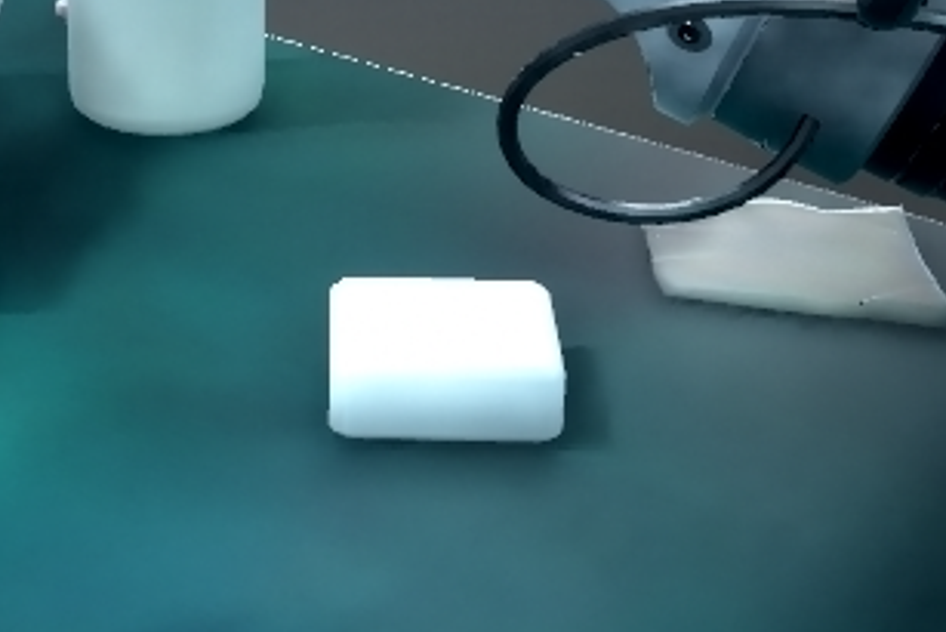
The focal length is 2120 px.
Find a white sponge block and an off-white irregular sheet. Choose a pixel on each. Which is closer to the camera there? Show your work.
White sponge block: at (448, 383), depth ≈ 52.2 cm
Off-white irregular sheet: at (827, 260), depth ≈ 61.4 cm
Comparison: 52.2 < 61.4
Closer to the camera: white sponge block
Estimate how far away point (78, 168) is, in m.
0.694
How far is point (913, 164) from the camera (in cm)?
32.1
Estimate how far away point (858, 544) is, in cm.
48.6
